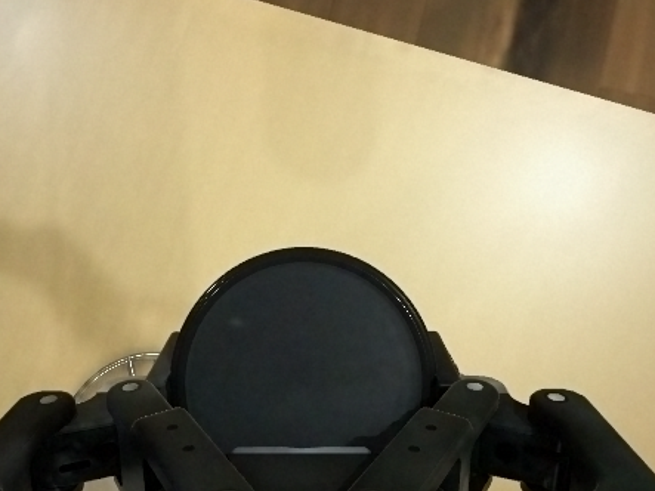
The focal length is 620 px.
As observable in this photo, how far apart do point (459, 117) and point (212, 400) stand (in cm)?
32.6

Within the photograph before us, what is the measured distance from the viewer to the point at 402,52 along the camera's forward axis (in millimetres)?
447

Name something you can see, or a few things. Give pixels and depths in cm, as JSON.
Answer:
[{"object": "paper towel holder", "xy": [124, 360], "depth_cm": 41.3}]

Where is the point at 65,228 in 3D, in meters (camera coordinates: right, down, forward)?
(-0.183, -0.012, 0.432)

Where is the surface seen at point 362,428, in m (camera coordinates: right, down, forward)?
(0.009, 0.049, 0.166)

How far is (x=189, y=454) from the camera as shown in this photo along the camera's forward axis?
0.12 metres

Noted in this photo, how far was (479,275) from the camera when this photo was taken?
0.42m

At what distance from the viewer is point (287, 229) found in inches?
16.91

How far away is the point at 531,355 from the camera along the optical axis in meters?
0.41

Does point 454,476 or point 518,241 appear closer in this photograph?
point 454,476

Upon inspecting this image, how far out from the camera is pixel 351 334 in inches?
6.73

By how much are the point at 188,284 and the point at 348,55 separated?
0.649 ft

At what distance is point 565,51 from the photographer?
4.002 feet

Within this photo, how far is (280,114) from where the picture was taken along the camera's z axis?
0.44 m

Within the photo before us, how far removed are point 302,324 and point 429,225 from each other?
270 mm

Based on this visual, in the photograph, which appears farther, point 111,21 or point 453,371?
point 111,21

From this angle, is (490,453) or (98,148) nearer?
(490,453)

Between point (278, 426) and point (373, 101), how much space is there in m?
0.32
